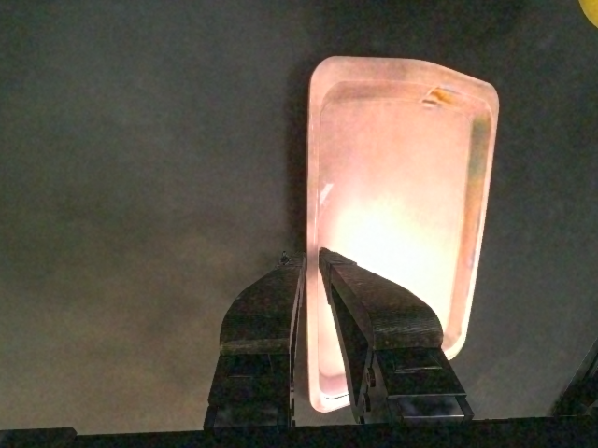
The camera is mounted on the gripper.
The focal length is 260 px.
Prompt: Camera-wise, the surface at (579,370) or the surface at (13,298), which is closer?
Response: the surface at (13,298)

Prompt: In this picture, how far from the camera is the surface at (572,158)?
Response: about 256 mm

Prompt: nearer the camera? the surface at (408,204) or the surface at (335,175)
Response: the surface at (335,175)

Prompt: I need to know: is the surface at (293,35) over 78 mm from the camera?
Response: yep

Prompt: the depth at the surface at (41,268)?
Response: about 115 mm

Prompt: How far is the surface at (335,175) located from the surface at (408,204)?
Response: about 63 mm

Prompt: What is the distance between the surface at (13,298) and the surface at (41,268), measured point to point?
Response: about 16 mm

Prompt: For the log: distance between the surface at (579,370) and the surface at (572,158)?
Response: about 317 mm

